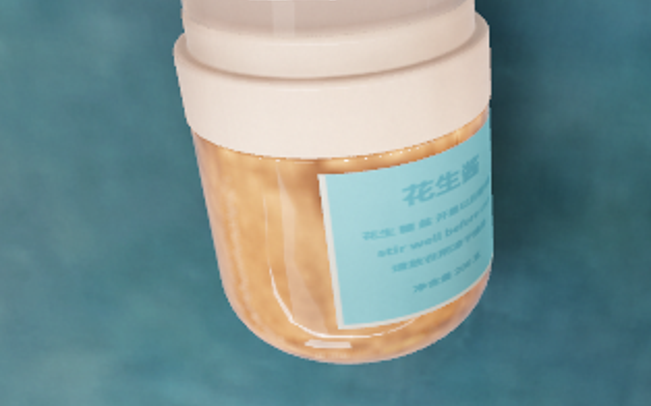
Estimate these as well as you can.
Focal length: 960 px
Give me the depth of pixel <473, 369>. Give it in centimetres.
The camera is 31 cm from pixel <473, 369>.
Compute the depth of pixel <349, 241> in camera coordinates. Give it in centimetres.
It's roughly 21 cm from the lens.
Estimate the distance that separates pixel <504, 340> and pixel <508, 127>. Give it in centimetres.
Just about 7 cm.
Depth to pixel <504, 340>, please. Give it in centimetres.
Maybe 30 cm.
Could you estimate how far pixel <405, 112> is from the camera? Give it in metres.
Around 0.20 m.
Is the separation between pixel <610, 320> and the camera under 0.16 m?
no
